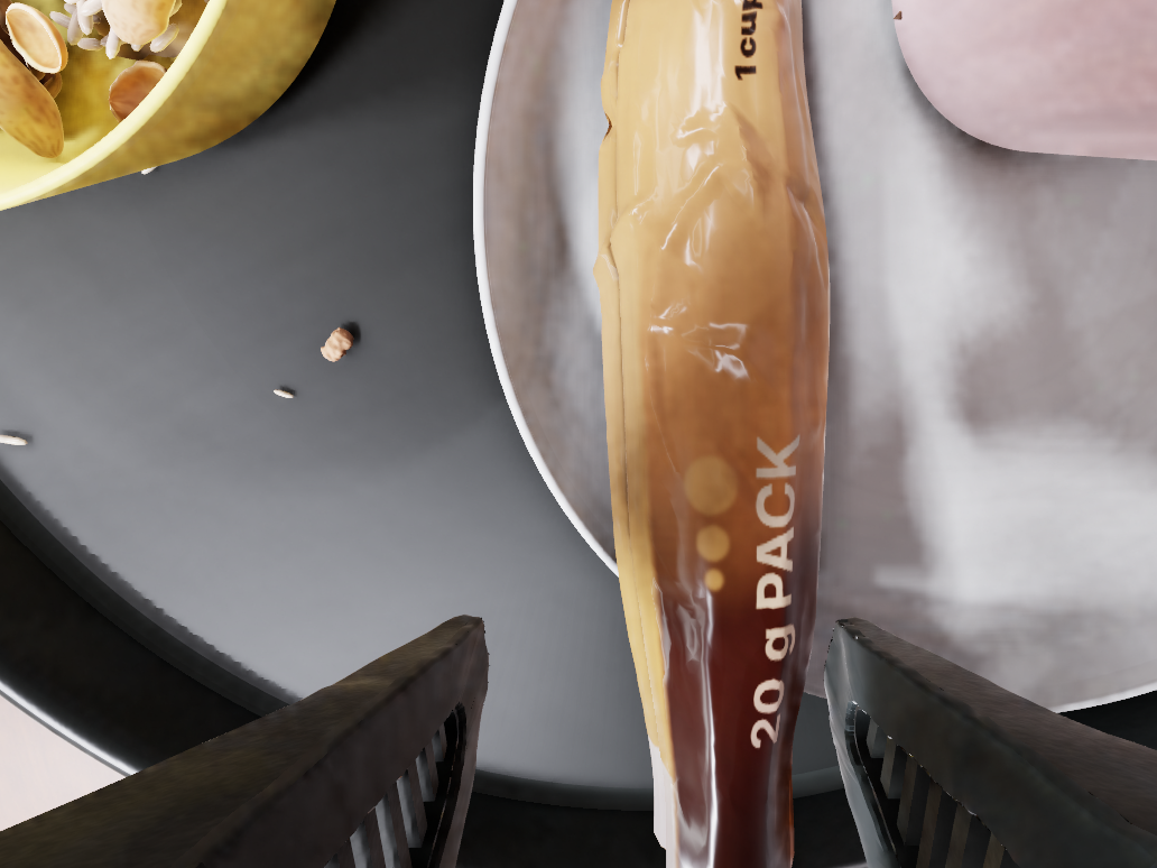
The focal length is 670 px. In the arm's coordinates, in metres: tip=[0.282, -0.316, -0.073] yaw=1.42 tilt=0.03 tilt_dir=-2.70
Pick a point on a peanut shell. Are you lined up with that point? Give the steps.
Peanut shell: pixel (9, 103)
Spot straight below the gripper: (657, 618)
Gap right in the picture ~ -0.105 m
Gap up in the picture ~ 0.080 m
Picture right, in the arm's axes = (cos(yaw), sin(yaw)) = (cos(1.42), sin(1.42)) = (0.150, 0.989)
Picture up, in the arm's axes = (-sin(yaw), cos(yaw)) = (-0.989, 0.150)
Move = gap right * picture right + gap up * picture up = -0.105 * (0.150, 0.989) + 0.080 * (-0.989, 0.150) = (-0.095, -0.092) m
Goal = tip + move = (0.282, -0.316) + (-0.095, -0.092) = (0.187, -0.408) m
Length of the move = sqrt((-0.095)**2 + (-0.092)**2) = 0.132 m
Lined up (within 0.02 m)? 0.132 >= 0.02, so no
